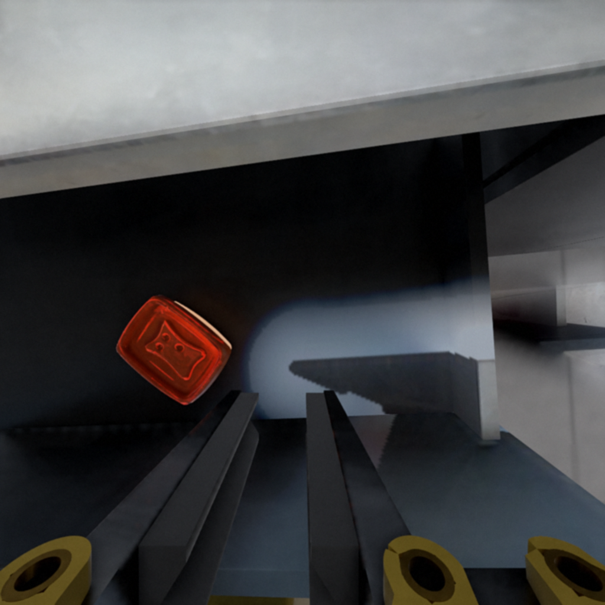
Operator: Give an estimate of the distance between the orange plastic lid @ (x=178, y=363) and pixel (x=97, y=424). [meters] Digits only.
Robot: 0.163
Operator: Is the distance from the camera to the orange plastic lid @ (x=178, y=363) greater than the distance to pixel (x=198, y=547)?
Robot: yep
Operator: Camera-to-pixel (x=211, y=239) range, in meters? Digits only.
Robot: 0.303
Operator: Has pixel (x=41, y=251) got more than 0.16m of space between it and the camera?
Robot: yep
